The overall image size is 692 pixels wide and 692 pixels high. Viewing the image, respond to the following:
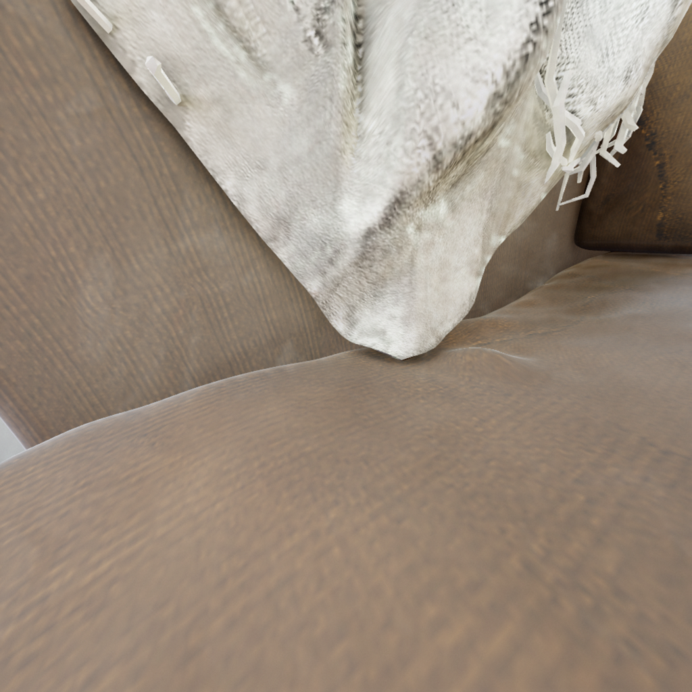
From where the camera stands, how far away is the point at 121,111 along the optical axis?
0.333ft

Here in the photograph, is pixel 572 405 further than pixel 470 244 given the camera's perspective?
No

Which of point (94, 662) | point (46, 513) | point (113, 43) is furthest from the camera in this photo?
point (113, 43)

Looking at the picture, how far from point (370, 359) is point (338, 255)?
0.170 feet

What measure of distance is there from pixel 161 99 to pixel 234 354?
4.65 inches

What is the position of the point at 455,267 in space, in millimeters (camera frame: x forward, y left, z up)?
(125, -56, 40)

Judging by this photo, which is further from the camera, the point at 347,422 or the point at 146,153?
the point at 146,153

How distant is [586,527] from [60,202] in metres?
0.197

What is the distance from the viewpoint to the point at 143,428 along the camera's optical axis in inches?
3.50

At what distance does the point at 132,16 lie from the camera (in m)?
0.088

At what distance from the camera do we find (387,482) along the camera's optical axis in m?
0.056

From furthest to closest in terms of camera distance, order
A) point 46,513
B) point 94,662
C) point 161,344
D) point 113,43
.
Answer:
point 161,344, point 113,43, point 46,513, point 94,662

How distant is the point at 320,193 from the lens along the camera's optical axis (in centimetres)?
10.3

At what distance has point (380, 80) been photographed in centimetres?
9.2

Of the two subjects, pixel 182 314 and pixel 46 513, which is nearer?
pixel 46 513

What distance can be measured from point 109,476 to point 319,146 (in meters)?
0.135

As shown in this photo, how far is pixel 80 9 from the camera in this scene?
0.086 meters

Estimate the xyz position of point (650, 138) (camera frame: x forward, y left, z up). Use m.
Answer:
(0.258, -0.319, 0.217)

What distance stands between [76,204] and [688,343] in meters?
0.273

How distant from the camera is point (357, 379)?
4.00 inches

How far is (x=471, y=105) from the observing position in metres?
0.081

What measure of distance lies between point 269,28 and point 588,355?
0.192 meters

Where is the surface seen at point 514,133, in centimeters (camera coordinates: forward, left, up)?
(11.0, -7.6, 9.5)
